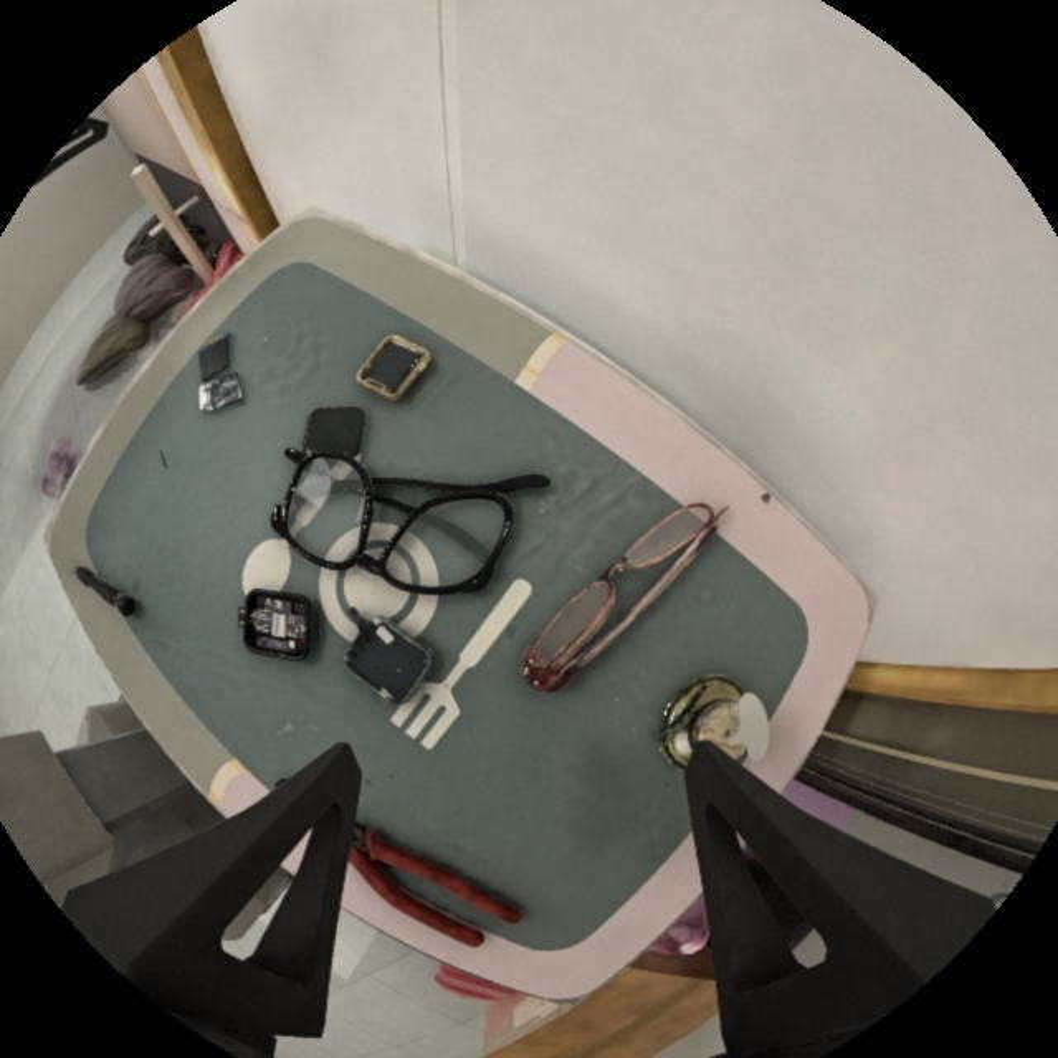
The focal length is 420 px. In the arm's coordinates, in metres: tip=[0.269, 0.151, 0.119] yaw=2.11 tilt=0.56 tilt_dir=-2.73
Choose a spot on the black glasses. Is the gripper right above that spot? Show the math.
Black glasses: at (433, 541)
Where the gripper would land: (506, 675)
Offset right in the picture ≈ -0.040 m
Offset up in the picture ≈ 0.074 m
Picture right, in the arm's axes = (cos(yaw), sin(yaw)) = (cos(2.11), sin(2.11)) = (-0.513, 0.858)
Picture up, in the arm's axes = (-sin(yaw), cos(yaw)) = (-0.858, -0.513)
Move = offset right · picture right + offset up · picture up = -0.040 · (-0.513, 0.858) + 0.074 · (-0.858, -0.513) = (-0.043, -0.072) m
Goal = tip + move = (0.269, 0.151) + (-0.043, -0.072) = (0.226, 0.079) m
Length of the move = √((-0.043)² + (-0.072)²) = 0.084 m
Lined up (within 0.02 m)? 0.084 ≥ 0.02, so no
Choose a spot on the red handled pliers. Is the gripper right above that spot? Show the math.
Red handled pliers: at (369, 868)
Where the gripper would land: (506, 675)
Offset right in the picture ≈ -0.086 m
Offset up in the picture ≈ -0.129 m
Picture right, in the arm's axes = (cos(yaw), sin(yaw)) = (cos(2.11), sin(2.11)) = (-0.513, 0.858)
Picture up, in the arm's axes = (-sin(yaw), cos(yaw)) = (-0.858, -0.513)
Move = offset right · picture right + offset up · picture up = -0.086 · (-0.513, 0.858) + (-0.129) · (-0.858, -0.513) = (0.155, -0.008) m
Goal = tip + move = (0.269, 0.151) + (0.155, -0.008) = (0.424, 0.143) m
Length of the move = √(0.155² + (-0.008)²) = 0.155 m
Lined up (within 0.02 m)? 0.155 ≥ 0.02, so no
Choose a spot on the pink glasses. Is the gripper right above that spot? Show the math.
Pink glasses: at (597, 600)
Where the gripper would land: (506, 675)
Offset right in the picture ≈ 0.048 m
Offset up in the picture ≈ 0.041 m
Picture right, in the arm's axes = (cos(yaw), sin(yaw)) = (cos(2.11), sin(2.11)) = (-0.513, 0.858)
Picture up, in the arm's axes = (-sin(yaw), cos(yaw)) = (-0.858, -0.513)
Move = offset right · picture right + offset up · picture up = 0.048 · (-0.513, 0.858) + 0.041 · (-0.858, -0.513) = (-0.060, 0.020) m
Goal = tip + move = (0.269, 0.151) + (-0.060, 0.020) = (0.209, 0.171) m
Length of the move = √((-0.060)² + 0.020²) = 0.063 m
Lined up (within 0.02 m)? 0.063 ≥ 0.02, so no
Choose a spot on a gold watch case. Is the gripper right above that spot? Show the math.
Gold watch case: at (389, 372)
Where the gripper would land: (506, 675)
Offset right in the picture ≈ -0.076 m
Offset up in the picture ≈ 0.182 m
Picture right, in the arm's axes = (cos(yaw), sin(yaw)) = (cos(2.11), sin(2.11)) = (-0.513, 0.858)
Picture up, in the arm's axes = (-sin(yaw), cos(yaw)) = (-0.858, -0.513)
Move = offset right · picture right + offset up · picture up = -0.076 · (-0.513, 0.858) + 0.182 · (-0.858, -0.513) = (-0.117, -0.159) m
Goal = tip + move = (0.269, 0.151) + (-0.117, -0.159) = (0.152, -0.008) m
Length of the move = √((-0.117)² + (-0.159)²) = 0.197 m
Lined up (within 0.02 m)? 0.197 ≥ 0.02, so no
